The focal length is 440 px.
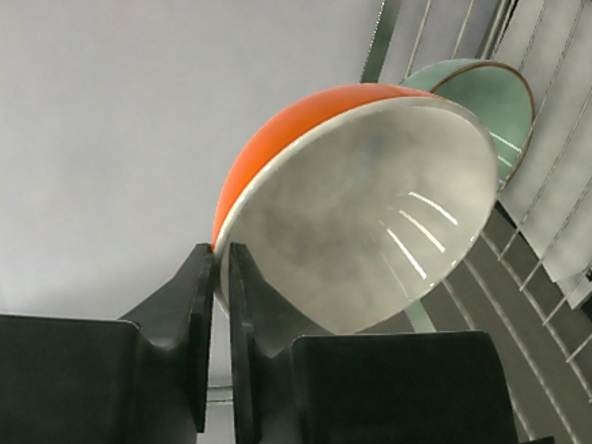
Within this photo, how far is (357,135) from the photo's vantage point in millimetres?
183

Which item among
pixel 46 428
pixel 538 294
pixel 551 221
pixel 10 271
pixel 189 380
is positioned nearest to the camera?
pixel 46 428

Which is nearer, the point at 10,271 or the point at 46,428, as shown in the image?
the point at 46,428

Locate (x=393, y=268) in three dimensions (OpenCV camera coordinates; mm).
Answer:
(47, 22, 208)

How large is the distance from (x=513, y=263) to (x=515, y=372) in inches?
3.28

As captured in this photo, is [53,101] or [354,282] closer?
[354,282]

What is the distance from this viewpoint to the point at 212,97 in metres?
0.323

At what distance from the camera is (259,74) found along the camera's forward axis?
12.59 inches

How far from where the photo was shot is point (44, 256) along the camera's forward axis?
38.0cm

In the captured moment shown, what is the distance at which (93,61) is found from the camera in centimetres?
27.5

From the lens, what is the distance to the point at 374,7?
0.303 metres

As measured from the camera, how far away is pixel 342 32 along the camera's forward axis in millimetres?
312

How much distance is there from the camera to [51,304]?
0.426 m

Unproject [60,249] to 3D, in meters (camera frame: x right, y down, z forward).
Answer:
(-0.226, 0.024, 0.380)

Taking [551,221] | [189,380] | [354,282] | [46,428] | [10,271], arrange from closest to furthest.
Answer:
[46,428] → [189,380] → [354,282] → [551,221] → [10,271]

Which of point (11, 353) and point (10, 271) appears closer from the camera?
point (11, 353)

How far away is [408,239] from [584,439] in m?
0.195

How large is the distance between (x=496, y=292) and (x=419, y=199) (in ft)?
0.581

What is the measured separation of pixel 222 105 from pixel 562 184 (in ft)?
0.828

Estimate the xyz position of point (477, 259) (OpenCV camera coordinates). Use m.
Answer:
(0.154, 0.029, 0.352)

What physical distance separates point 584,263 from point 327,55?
0.234m

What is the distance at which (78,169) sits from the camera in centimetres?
33.0

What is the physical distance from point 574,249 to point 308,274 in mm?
180
